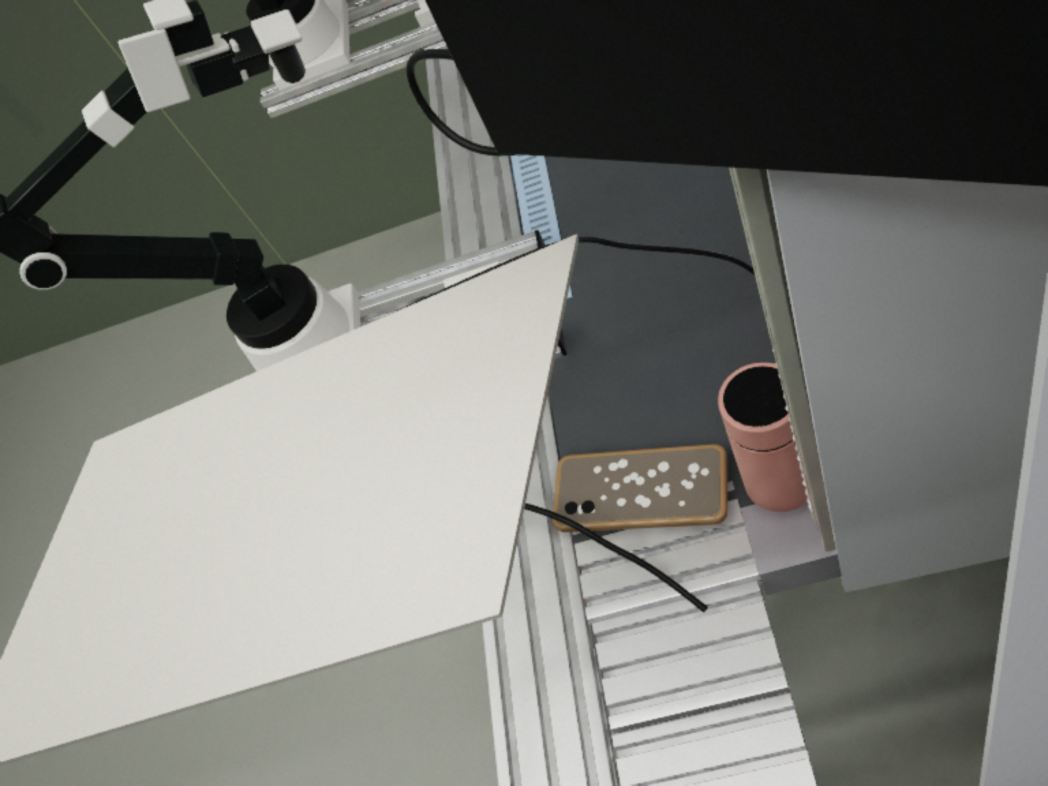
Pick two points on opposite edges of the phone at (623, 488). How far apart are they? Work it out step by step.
Real size ≈ 15.2 cm
Edge pixels: (554, 492), (727, 484)
Size in pixels = √((727 − 554)² + (492 − 484)²) = 173 px
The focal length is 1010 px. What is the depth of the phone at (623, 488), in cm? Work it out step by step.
Distance = focal length × real size / size in pixels = 1010 × 15.2 / 173 = 88.7 cm
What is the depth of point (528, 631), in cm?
84.4
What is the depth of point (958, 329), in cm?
55.6
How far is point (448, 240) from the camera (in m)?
1.134
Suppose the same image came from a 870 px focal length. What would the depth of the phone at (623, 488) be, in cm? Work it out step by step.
Distance = focal length × real size / size in pixels = 870 × 15.2 / 173 = 76.4 cm
